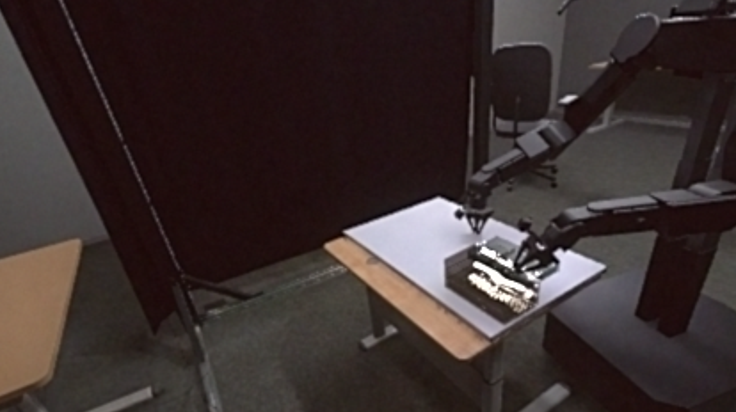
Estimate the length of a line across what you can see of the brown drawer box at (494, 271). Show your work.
Real span ≈ 25.1 cm
Endpoints: (461, 250), (538, 299)
Apparent span = sqrt((538 - 461)^2 + (299 - 250)^2) = 91 px
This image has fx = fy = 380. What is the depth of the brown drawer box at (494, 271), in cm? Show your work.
Distance = focal length * real span / apparent span = 380 * 25.1 / 91 = 104.8 cm
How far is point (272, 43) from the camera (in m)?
1.844
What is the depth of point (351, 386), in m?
1.633
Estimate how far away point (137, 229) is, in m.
1.746
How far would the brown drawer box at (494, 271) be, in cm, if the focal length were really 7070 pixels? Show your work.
Distance = focal length * real span / apparent span = 7070 * 25.1 / 91 = 1950.1 cm
